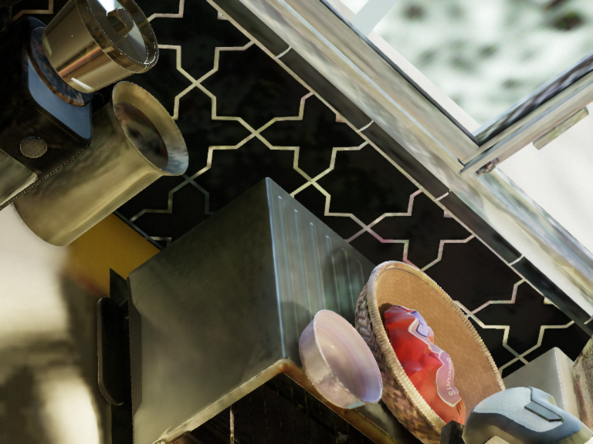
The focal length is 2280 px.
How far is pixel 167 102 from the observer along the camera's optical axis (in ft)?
9.038

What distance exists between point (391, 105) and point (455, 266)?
9.74 inches

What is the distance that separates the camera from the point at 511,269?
297.5 centimetres

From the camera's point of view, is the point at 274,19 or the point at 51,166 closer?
the point at 51,166

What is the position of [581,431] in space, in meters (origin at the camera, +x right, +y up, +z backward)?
(0.265, -0.194, -2.118)

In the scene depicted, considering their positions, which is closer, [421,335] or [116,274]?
[421,335]

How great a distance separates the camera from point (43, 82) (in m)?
2.520

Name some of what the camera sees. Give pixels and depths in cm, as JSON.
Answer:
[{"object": "bowl", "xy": [346, 368], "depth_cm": 251.2}]

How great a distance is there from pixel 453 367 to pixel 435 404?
141mm

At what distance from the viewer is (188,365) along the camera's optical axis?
8.357 ft

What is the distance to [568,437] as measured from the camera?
2110 mm

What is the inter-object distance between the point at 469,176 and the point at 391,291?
330mm

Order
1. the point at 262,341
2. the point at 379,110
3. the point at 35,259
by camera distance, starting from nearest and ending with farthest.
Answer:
the point at 262,341 < the point at 35,259 < the point at 379,110

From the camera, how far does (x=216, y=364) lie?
98.88 inches

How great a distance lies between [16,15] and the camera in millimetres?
2654

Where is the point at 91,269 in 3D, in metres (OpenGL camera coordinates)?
(-0.246, -0.057, -2.744)

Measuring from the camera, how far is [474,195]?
294.2cm

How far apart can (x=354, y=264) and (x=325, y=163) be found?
17.7 centimetres
